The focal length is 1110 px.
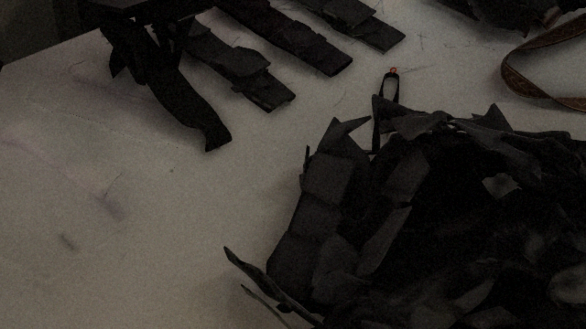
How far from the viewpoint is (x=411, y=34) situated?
1369mm

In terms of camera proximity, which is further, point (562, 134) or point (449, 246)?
point (562, 134)

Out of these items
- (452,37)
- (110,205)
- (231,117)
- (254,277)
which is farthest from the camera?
(452,37)

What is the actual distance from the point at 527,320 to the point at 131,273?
0.390m

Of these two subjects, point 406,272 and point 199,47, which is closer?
point 406,272

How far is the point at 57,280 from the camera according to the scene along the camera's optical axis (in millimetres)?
1100

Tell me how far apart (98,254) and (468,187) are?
0.385 m

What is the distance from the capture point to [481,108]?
1280 mm

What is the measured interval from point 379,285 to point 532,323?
147mm

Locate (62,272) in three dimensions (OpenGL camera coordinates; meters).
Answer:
(-0.230, -0.108, -1.107)

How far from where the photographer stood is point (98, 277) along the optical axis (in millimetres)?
1104

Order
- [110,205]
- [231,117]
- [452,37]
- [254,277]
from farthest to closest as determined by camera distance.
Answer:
[452,37] → [231,117] → [110,205] → [254,277]

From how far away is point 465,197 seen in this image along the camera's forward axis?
1.154m

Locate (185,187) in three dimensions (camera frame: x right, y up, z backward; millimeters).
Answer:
(-115, -25, -1188)

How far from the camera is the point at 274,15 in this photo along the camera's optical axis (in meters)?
1.372

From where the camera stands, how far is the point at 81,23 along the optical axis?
1.707 metres

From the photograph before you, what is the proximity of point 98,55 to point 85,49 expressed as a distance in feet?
0.063

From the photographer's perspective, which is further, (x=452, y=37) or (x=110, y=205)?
(x=452, y=37)

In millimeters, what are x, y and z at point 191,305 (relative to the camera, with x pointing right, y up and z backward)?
(-99, -138, -1082)

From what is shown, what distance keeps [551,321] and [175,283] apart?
365 millimetres

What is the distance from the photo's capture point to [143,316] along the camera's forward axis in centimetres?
107.2

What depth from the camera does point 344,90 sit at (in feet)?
4.254

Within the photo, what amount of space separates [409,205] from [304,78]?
0.269 m
